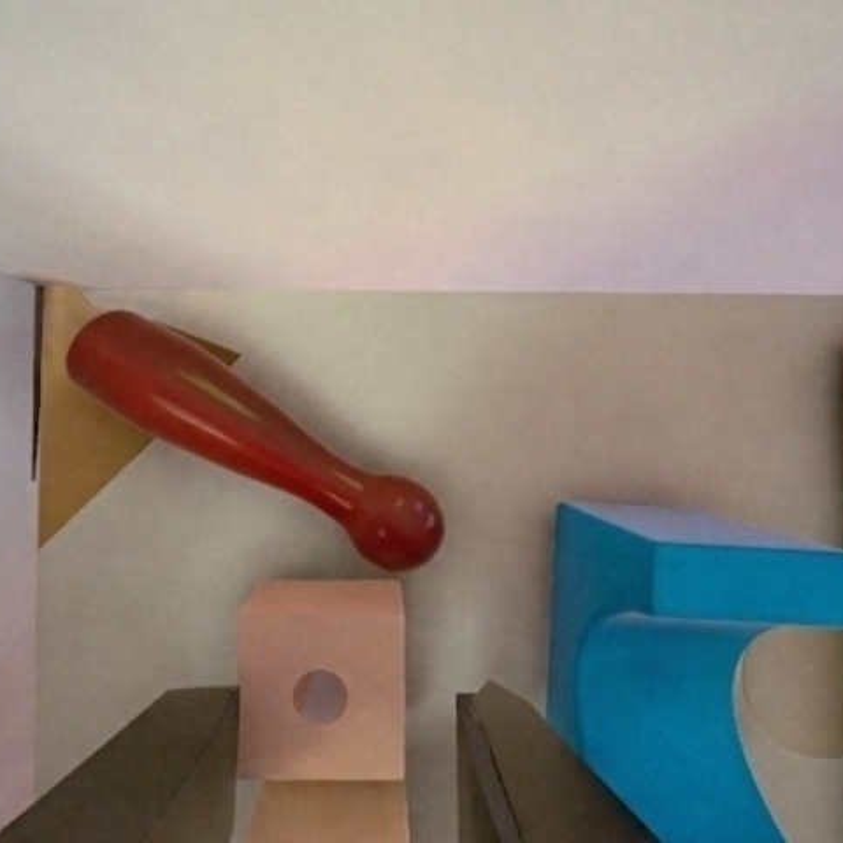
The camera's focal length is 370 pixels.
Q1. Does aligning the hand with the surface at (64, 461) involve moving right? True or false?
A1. False.

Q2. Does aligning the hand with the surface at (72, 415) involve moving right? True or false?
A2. False.

